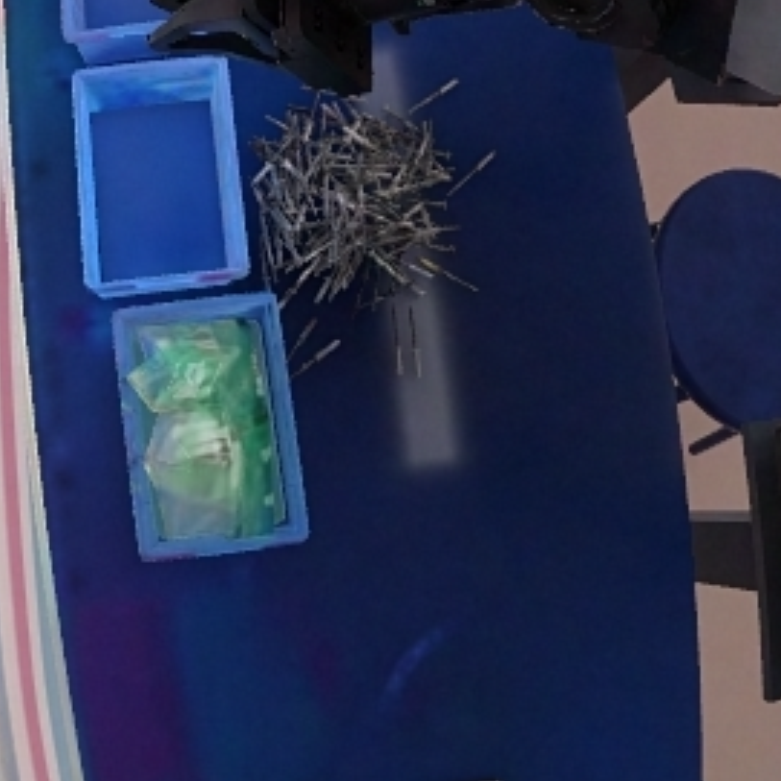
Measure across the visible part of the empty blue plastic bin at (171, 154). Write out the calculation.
Physical size ≈ 9.8 cm
Edge pixels: (77, 185), (239, 167)
Apparent size = √((239 − 77)² + (185 − 167)²) = 163 px
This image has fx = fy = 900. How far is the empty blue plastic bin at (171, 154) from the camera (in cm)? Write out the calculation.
Depth = focal length × physical size / apparent size = 900 × 9.8 / 163 = 54.1 cm
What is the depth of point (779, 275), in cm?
91.9
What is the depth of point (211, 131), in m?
0.580
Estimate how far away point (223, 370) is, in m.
0.526
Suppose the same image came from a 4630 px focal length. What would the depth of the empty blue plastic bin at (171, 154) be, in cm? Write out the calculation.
Depth = focal length × physical size / apparent size = 4630 × 9.8 / 163 = 278.4 cm
